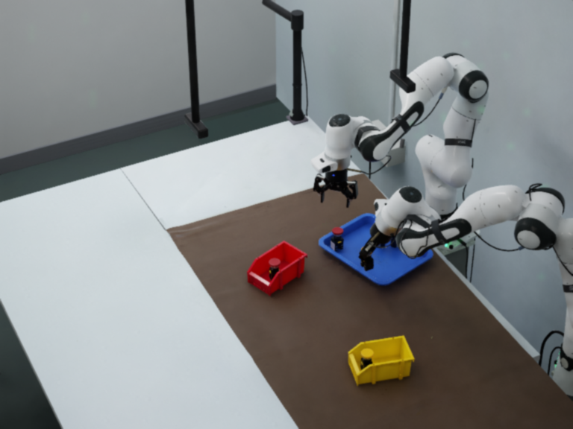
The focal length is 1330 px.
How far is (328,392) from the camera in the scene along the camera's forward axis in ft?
13.27

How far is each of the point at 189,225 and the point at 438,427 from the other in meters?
1.27

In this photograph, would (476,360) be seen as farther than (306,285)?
No

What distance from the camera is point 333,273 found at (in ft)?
14.77

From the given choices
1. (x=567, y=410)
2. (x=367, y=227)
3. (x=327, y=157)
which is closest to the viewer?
(x=567, y=410)

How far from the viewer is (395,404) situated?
4002 millimetres

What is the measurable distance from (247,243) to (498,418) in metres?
1.15

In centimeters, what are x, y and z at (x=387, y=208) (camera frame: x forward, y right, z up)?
(413.2, 31.3, 1.7)

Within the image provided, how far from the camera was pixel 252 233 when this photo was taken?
15.365ft

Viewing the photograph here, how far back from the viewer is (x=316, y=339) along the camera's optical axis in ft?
13.90

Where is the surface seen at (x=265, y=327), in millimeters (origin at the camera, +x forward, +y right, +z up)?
(4285, -68, -363)

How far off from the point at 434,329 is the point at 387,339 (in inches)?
8.77

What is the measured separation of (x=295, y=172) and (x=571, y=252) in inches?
54.95

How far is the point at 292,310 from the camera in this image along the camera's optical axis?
435.2 centimetres

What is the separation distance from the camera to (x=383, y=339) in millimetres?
4121

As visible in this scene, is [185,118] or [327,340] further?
[327,340]

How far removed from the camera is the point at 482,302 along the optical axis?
4384mm
